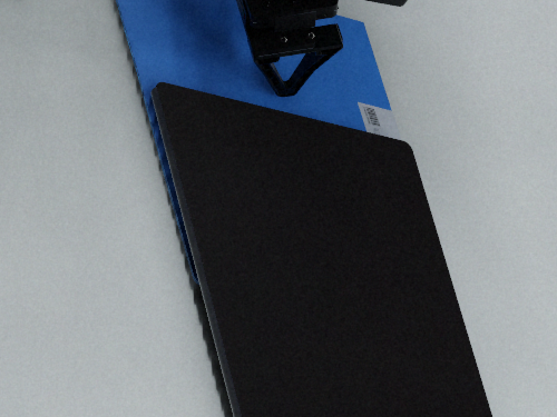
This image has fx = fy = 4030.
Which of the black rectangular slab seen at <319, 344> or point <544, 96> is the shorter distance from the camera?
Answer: the black rectangular slab seen at <319, 344>
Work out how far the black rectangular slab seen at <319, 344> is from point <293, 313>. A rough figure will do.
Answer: ~3 cm
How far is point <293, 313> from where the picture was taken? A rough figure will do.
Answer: ~281 cm
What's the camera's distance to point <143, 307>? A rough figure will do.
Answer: ~274 cm
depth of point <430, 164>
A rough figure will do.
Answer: ~307 cm
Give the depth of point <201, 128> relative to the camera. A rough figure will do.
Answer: ~288 cm
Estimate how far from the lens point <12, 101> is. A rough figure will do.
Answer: ~279 cm
